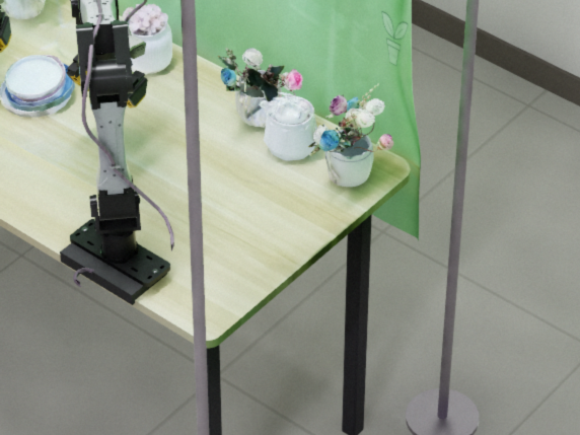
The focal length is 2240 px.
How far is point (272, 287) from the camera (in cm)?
412.0
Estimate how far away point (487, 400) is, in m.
4.92
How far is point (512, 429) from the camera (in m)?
4.86
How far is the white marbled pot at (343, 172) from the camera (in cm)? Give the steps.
True size: about 16.1 cm
Edges: (347, 101), (366, 180)
Apparent size = sqrt((366 - 347)^2 + (180 - 101)^2) = 81 px
Distance = focal length * true size / apparent size = 2240 * 16.1 / 81 = 445.2 cm
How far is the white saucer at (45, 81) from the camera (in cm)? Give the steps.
True size: about 11.5 cm
Edges: (5, 76), (62, 76)
Apparent size = 62 - 5 = 57 px
Distance = focal length * true size / apparent size = 2240 * 11.5 / 57 = 451.9 cm
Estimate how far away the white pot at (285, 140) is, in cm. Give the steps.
True size: about 13.2 cm
Edges: (284, 93), (294, 160)
Apparent size = sqrt((294 - 284)^2 + (160 - 93)^2) = 68 px
Distance = focal length * true size / apparent size = 2240 * 13.2 / 68 = 434.8 cm
